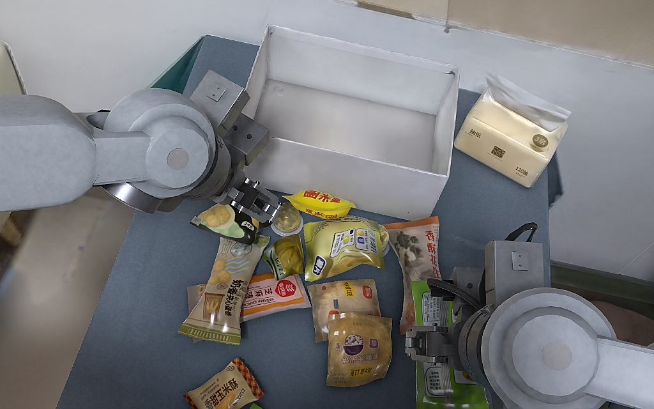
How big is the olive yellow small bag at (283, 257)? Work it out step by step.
Real span ≈ 5.3 cm
Opposite edges: (266, 263), (303, 251)
Span in the image = √((303 − 266)² + (263 − 251)²) = 39 px
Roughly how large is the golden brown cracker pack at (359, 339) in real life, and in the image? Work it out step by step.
Real span ≈ 8.8 cm
Opposite edges: (358, 385), (360, 313)
Span in the image = √((360 − 358)² + (385 − 313)²) = 72 px
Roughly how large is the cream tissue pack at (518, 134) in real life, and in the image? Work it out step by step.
Real span ≈ 13.6 cm
Opposite edges: (470, 110), (554, 152)
Span in the image = √((554 − 470)² + (152 − 110)²) = 94 px
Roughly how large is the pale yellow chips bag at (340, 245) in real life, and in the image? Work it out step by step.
Real span ≈ 10.3 cm
Opposite edges: (306, 252), (379, 239)
Span in the image = √((379 − 306)² + (252 − 239)²) = 74 px
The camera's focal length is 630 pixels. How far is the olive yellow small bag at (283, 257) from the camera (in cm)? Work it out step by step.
Depth = focal length × real span / span in the image = 630 × 5.3 / 39 = 85.6 cm
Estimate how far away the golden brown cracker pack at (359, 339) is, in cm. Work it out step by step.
Depth = focal length × real span / span in the image = 630 × 8.8 / 72 = 77.0 cm
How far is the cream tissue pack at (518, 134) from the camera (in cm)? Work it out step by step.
Depth = focal length × real span / span in the image = 630 × 13.6 / 94 = 91.1 cm
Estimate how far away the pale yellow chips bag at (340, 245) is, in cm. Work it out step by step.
Depth = focal length × real span / span in the image = 630 × 10.3 / 74 = 87.7 cm
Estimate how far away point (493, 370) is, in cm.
44.1
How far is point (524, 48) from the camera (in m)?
1.002
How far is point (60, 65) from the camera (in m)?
1.219
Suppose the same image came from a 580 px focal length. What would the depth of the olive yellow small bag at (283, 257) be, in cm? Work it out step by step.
Depth = focal length × real span / span in the image = 580 × 5.3 / 39 = 78.8 cm
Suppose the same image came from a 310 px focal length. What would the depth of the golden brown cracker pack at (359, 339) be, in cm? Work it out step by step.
Depth = focal length × real span / span in the image = 310 × 8.8 / 72 = 37.9 cm
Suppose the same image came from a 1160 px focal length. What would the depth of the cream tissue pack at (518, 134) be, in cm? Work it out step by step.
Depth = focal length × real span / span in the image = 1160 × 13.6 / 94 = 167.8 cm
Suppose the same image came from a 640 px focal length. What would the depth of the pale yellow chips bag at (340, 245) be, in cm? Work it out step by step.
Depth = focal length × real span / span in the image = 640 × 10.3 / 74 = 89.1 cm
